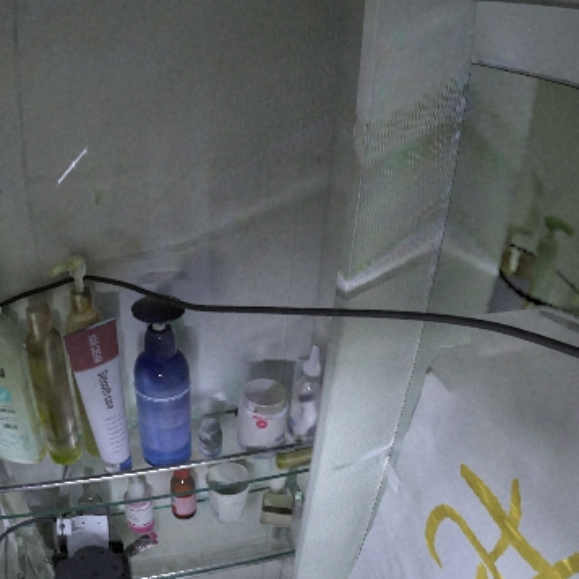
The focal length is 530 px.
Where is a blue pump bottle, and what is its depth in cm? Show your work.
Pixel: (154, 378)
Edges: (136, 408), (191, 405)
Size in pixels = √((191 − 136)² + (408 − 405)²) = 55 px
Real size ≈ 6.3 cm
Depth = focal length × real size / size in pixels = 530 × 6.3 / 55 = 60.7 cm
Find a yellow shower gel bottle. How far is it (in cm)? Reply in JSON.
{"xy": [55, 385], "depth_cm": 55.4}
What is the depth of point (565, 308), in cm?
29.1
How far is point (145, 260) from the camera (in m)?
0.59
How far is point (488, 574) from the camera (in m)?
0.38
